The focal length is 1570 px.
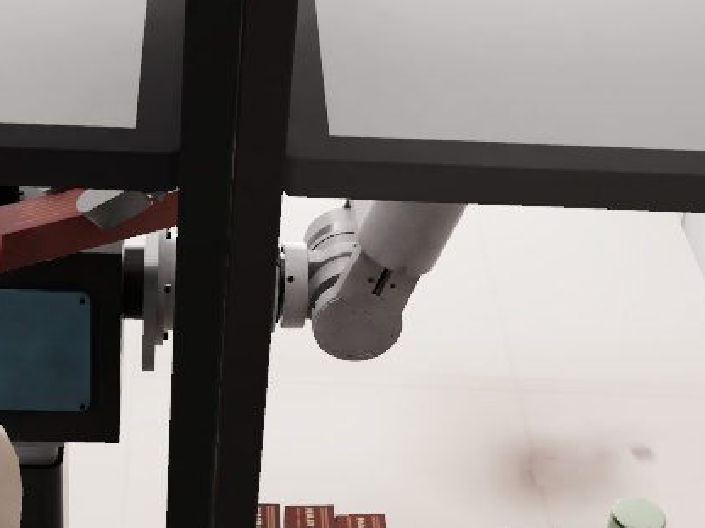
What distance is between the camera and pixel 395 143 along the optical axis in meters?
0.850

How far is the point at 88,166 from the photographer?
821mm

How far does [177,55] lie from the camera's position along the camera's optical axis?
0.908 m

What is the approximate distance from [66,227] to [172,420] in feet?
1.419

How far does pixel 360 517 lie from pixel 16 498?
1.954ft

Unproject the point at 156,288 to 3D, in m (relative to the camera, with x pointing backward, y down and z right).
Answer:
(-1.743, 0.028, -0.218)

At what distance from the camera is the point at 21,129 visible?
2.711 ft

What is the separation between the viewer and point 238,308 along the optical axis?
88.1 cm

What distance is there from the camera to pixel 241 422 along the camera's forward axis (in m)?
0.931

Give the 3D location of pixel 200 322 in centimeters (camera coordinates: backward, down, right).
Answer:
(-88.5, 3.3, -8.6)

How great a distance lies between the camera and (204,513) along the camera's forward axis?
0.973 meters

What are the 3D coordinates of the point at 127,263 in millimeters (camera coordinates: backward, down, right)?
(-1795, -1, -258)

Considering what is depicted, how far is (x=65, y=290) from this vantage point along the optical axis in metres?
1.734

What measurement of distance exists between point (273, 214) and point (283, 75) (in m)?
0.085

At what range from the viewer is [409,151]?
84.4 centimetres

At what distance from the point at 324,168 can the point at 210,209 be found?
0.213ft
